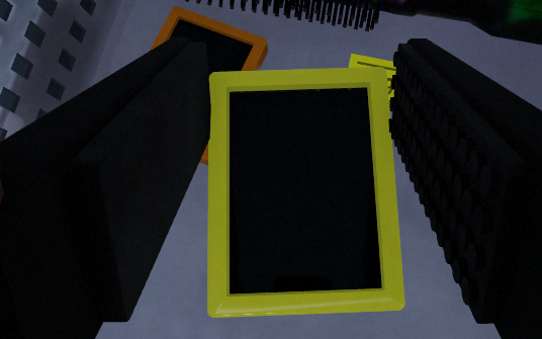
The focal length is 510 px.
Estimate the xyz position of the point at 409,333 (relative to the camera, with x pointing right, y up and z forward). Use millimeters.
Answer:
(47, -56, 171)

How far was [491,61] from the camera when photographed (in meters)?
0.199

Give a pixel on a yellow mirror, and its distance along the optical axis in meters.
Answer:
(319, 137), 0.111 meters

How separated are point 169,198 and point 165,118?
0.039 ft

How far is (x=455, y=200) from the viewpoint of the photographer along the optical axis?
0.065 meters

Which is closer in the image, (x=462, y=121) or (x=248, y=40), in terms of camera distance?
(x=462, y=121)

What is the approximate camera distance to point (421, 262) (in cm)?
17.7

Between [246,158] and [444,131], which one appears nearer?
[444,131]

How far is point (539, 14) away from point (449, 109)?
13.6cm

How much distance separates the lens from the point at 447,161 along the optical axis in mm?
67

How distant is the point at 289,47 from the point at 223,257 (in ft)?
0.400

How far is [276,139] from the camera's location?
111 millimetres

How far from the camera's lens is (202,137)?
103 millimetres

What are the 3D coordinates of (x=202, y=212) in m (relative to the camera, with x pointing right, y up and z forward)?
(-0.025, -0.016, 0.187)

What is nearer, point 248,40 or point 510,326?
point 510,326

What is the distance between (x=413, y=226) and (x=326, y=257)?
0.286ft

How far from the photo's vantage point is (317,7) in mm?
187

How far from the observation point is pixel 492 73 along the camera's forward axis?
197mm
